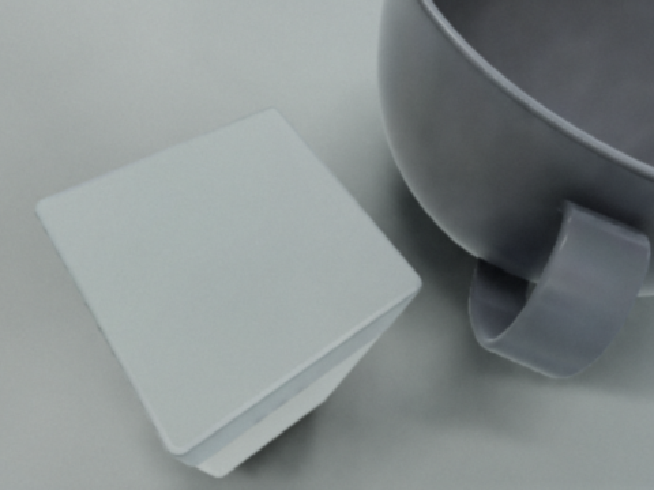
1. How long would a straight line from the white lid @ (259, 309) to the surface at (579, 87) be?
27.4 centimetres.
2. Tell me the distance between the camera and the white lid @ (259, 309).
8.8 centimetres.
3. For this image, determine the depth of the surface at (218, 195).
9.9 centimetres.
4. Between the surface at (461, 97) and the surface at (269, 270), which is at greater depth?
The surface at (461, 97).
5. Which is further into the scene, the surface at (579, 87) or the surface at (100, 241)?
The surface at (579, 87).
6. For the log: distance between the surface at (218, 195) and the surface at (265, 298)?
2.5 centimetres.
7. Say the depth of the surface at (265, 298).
9.0 centimetres.
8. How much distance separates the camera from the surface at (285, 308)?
8.9 centimetres.
